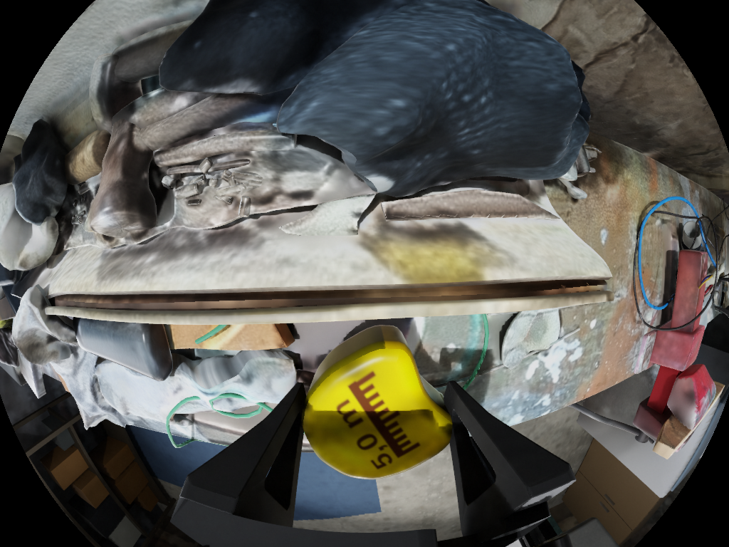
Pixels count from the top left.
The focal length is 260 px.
| tip-to-red bench vise at <651, 345> offset | 347 millimeters to the right, 51 millimeters down, 36 millimeters forward |
| the white scrap at <320, 217> left/right of gripper | left |
| gripper advance to level with the white scrap at <320, 217> | 38 millimeters |
